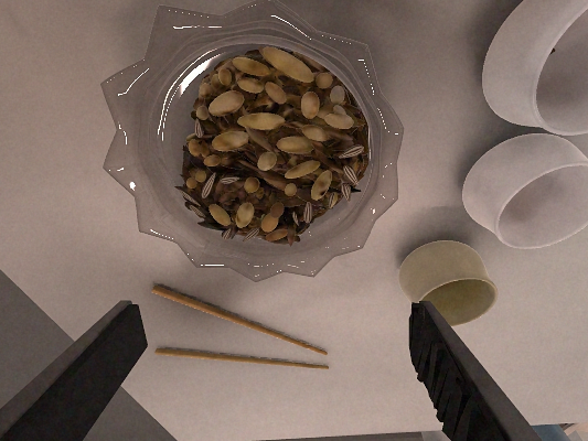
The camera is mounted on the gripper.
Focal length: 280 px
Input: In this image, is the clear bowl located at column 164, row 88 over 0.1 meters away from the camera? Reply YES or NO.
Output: YES
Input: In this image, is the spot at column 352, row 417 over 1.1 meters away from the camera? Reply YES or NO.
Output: NO
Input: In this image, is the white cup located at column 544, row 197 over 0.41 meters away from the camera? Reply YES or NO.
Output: NO
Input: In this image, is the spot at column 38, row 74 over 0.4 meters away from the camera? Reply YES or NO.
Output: NO
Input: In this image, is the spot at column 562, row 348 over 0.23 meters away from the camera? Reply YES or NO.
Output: YES
